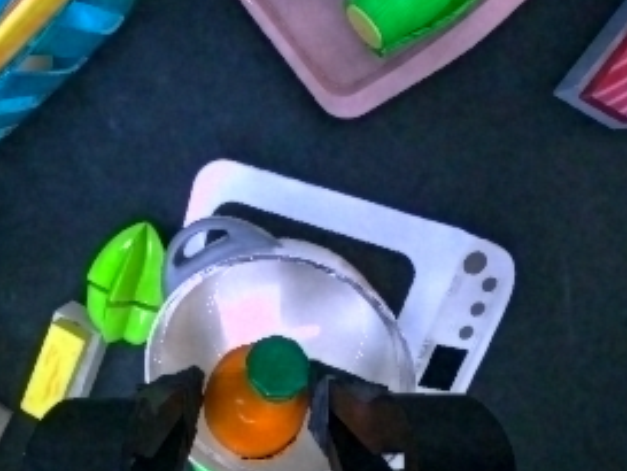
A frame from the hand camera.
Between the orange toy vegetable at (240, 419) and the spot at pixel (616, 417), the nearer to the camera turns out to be the orange toy vegetable at (240, 419).
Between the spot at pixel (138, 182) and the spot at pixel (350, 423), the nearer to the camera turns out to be the spot at pixel (350, 423).
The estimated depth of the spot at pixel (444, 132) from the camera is 24.3 cm.
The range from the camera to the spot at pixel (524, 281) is 26.2 cm.
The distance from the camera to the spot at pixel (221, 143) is 24.1 cm.
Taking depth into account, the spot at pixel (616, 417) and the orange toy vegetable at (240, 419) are 26.0 cm apart.
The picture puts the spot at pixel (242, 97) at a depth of 23.6 cm.
